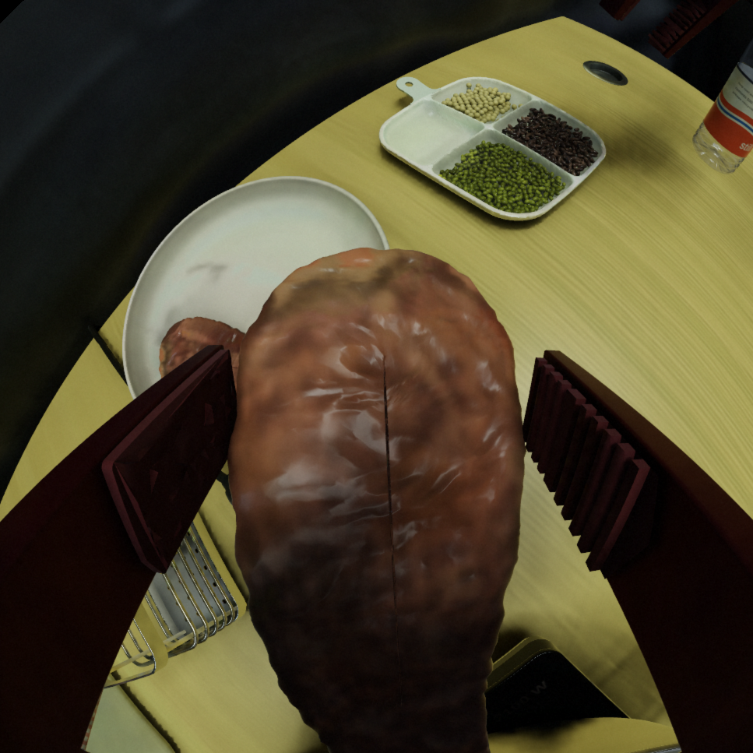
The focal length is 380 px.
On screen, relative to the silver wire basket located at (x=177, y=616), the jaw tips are higher.
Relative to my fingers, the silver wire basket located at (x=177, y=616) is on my left.
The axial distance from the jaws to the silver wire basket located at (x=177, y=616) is 5.0 cm.
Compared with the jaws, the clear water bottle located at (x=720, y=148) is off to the right.
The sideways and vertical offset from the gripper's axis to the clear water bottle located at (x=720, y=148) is 34.3 cm to the right and 17.0 cm up.
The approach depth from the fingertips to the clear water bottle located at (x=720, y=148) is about 23.1 cm.
